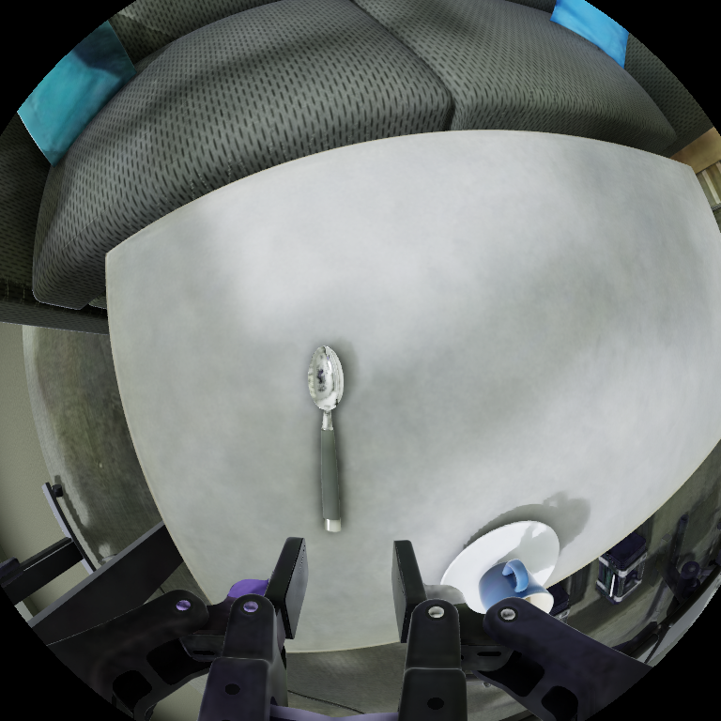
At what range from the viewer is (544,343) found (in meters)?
0.238

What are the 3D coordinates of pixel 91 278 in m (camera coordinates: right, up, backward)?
(-0.471, 0.144, -0.344)

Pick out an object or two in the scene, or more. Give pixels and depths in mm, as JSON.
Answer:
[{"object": "spoon", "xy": [331, 374], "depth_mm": 237}]

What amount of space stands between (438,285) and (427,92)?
296 millimetres

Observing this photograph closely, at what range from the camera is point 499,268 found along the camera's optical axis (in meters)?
0.239

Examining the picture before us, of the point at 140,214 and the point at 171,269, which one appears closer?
the point at 171,269

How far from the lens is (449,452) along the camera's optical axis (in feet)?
0.782

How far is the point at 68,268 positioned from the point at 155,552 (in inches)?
20.38

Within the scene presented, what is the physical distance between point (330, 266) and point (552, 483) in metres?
0.303

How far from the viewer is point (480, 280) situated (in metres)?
0.239

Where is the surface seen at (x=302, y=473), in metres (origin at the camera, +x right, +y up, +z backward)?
(-0.051, -0.099, -0.240)

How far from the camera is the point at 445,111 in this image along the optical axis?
0.293 meters

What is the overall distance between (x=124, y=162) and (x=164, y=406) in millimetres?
353

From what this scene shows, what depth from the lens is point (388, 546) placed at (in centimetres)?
23.8

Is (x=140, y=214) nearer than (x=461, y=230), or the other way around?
(x=461, y=230)

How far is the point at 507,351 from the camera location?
238mm

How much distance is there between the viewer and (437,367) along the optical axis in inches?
9.42
